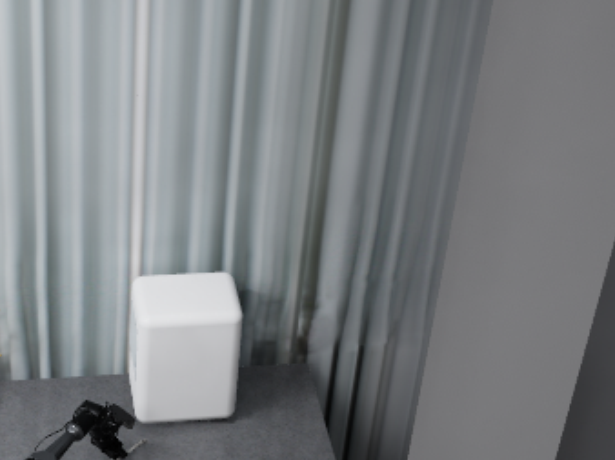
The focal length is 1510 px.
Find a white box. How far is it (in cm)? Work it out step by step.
Pixel: (166, 326)
Opposite edges: (185, 274), (185, 419)
Span in the image = 419 - 274 = 145 px
Real span ≈ 43.9 cm
Depth = focal length * real span / span in the image = 1510 * 43.9 / 145 = 457.2 cm
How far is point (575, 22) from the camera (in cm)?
429.7
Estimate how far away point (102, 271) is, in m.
4.426
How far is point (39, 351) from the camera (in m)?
4.572
